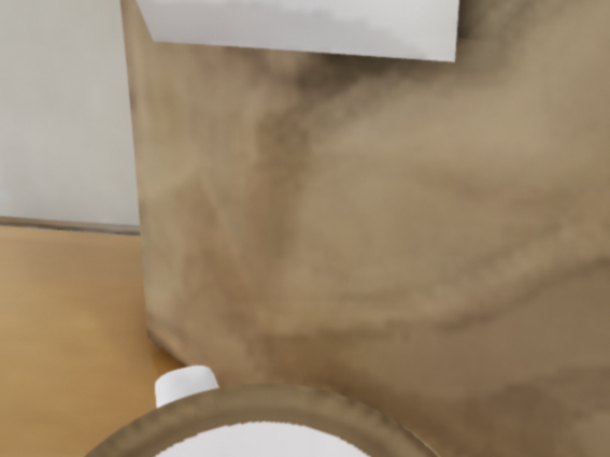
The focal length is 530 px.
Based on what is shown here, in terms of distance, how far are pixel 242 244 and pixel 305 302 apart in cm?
3.4

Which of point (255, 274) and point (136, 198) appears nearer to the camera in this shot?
point (255, 274)

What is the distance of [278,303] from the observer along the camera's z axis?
173 millimetres

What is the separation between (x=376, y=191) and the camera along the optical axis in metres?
0.141

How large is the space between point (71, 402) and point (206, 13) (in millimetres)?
176

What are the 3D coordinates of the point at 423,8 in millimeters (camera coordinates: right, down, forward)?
(23, -43, 105)

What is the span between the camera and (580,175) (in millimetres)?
98

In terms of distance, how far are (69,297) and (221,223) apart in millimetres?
146

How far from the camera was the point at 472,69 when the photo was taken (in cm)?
12.0

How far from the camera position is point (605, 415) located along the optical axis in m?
0.112

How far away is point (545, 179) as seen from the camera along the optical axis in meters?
0.103

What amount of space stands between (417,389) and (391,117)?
0.242 ft

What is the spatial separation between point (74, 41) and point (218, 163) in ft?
0.611

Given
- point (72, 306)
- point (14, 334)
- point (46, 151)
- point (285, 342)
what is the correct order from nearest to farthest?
point (285, 342), point (14, 334), point (72, 306), point (46, 151)

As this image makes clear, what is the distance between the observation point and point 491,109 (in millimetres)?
115

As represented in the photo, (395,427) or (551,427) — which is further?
(551,427)

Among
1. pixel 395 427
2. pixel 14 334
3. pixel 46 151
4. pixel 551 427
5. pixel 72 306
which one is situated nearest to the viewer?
pixel 395 427

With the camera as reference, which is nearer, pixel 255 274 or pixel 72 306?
pixel 255 274

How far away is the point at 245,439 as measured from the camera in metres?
0.094

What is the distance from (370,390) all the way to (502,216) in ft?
0.246

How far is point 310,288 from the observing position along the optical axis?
16.2 cm

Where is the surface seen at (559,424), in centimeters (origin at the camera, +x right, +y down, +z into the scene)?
(5.7, 4.4, 11.9)

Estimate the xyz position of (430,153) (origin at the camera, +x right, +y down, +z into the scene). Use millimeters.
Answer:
(30, -18, 126)
